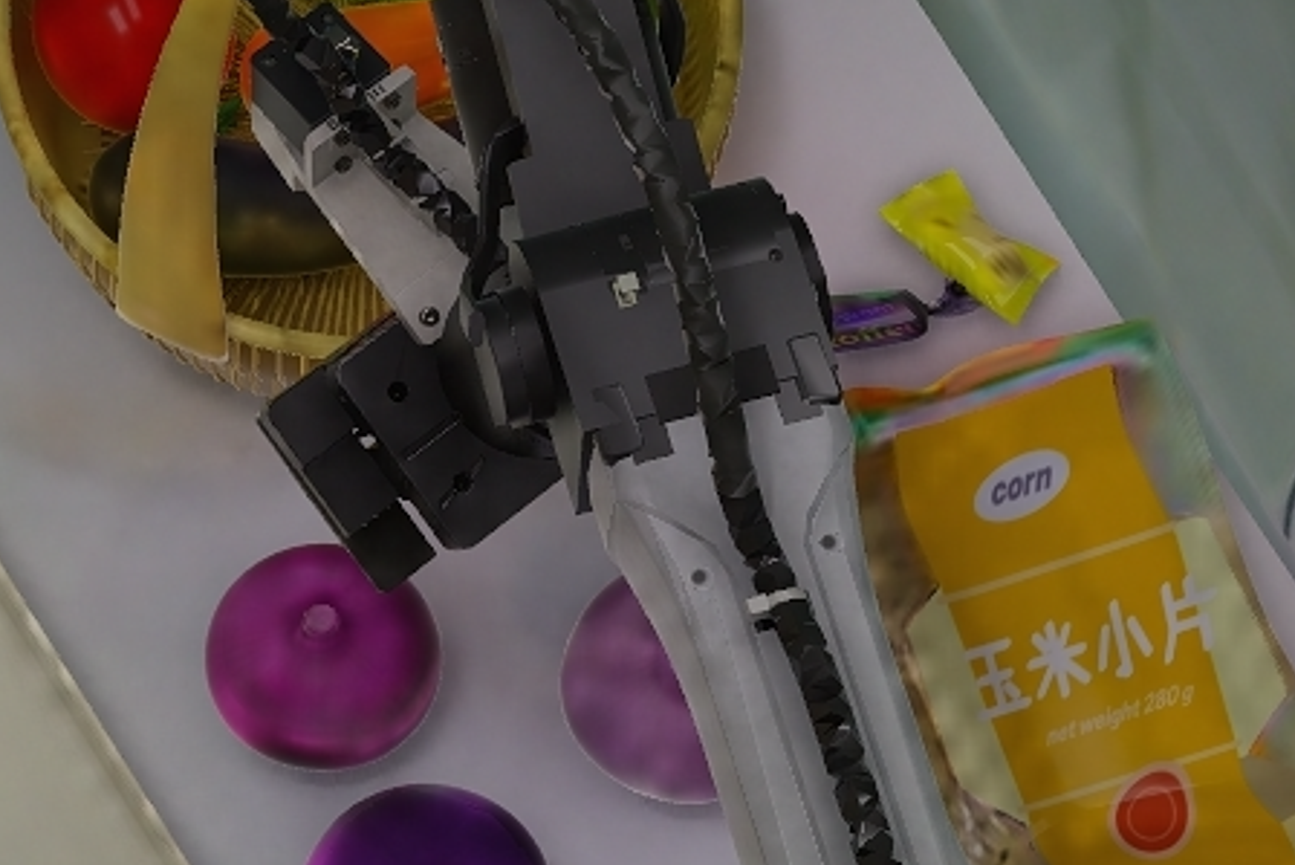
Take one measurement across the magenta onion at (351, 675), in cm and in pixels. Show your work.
True size ≈ 7.6 cm
Opposite edges: (217, 608), (427, 713)
Size in the image = sqrt((427 - 217)^2 + (713 - 608)^2) = 235 px
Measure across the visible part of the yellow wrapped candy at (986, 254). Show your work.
True size ≈ 5.5 cm
Opposite edges: (910, 191), (1034, 294)
Size in the image = sqrt((1034 - 910)^2 + (294 - 191)^2) = 161 px
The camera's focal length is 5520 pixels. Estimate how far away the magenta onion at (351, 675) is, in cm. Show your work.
Distance = focal length * true size / size in the image = 5520 * 7.6 / 235 = 178.5 cm
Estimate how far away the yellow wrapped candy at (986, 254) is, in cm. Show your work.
Distance = focal length * true size / size in the image = 5520 * 5.5 / 161 = 188.6 cm
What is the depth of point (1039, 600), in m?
1.781
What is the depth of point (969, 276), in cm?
186.1
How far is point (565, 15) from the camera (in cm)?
131.2
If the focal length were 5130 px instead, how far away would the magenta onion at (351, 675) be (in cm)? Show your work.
Distance = focal length * true size / size in the image = 5130 * 7.6 / 235 = 165.9 cm
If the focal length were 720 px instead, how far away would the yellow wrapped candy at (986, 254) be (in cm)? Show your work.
Distance = focal length * true size / size in the image = 720 * 5.5 / 161 = 24.6 cm
